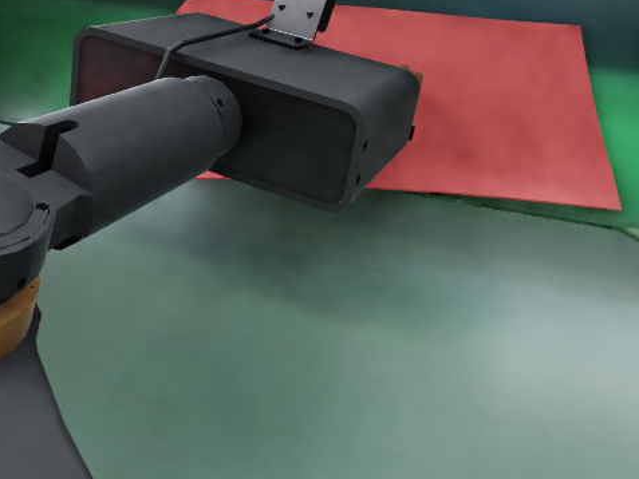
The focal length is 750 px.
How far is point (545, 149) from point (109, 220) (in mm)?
275

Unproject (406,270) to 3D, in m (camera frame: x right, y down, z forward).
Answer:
(0.045, 0.015, 0.386)

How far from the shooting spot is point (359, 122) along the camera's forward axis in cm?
29.3

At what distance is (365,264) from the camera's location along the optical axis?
1.280 ft

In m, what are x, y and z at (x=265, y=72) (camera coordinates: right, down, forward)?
(-0.023, -0.071, 0.310)

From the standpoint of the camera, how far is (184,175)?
0.918 feet

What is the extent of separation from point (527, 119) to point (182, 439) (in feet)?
0.871

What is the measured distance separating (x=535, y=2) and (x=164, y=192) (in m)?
0.376

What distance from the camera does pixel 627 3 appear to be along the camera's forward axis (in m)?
0.531

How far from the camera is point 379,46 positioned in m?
0.498

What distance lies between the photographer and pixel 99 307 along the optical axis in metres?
0.380

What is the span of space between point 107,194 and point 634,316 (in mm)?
257

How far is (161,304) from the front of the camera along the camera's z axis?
37.9cm

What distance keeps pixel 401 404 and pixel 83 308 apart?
0.161m

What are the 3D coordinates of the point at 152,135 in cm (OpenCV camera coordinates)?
(-5.7, -3.6, 25.6)

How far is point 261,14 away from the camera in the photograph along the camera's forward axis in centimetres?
52.7

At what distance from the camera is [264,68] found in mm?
315
